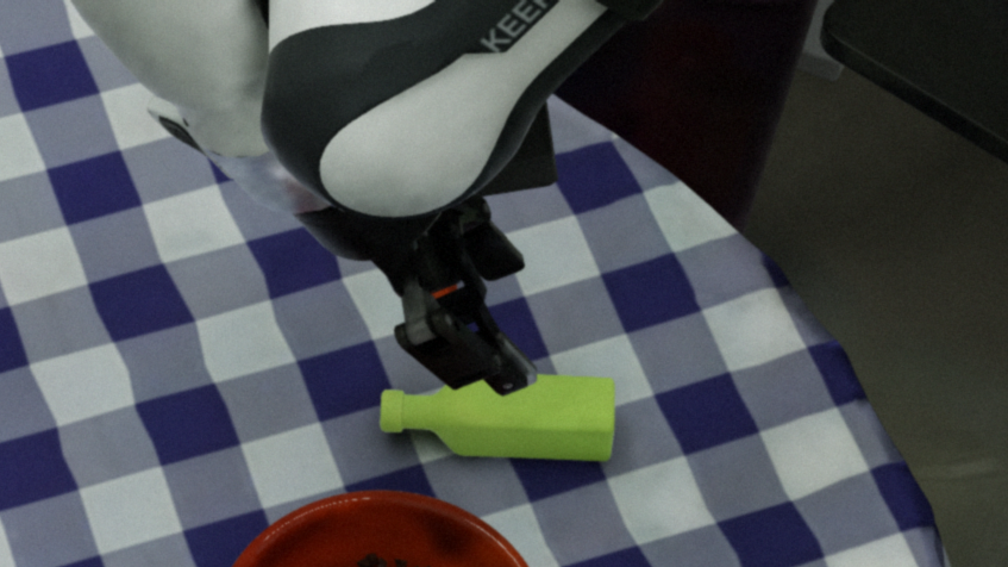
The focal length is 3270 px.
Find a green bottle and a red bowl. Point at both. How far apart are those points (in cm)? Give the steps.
Green bottle: pixel (565, 409), depth ≈ 167.2 cm
Red bowl: pixel (449, 550), depth ≈ 162.8 cm
Offset in the image plane ≈ 9.4 cm
Depth offset = 167.2 − 162.8 = 4.4 cm
Straight-line distance = √(offset in the image plane² + depth offset²) = √(9.4² + 4.4²) = 10.4 cm
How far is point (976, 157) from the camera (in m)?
2.72
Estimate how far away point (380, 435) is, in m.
1.70
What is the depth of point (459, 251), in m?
1.49
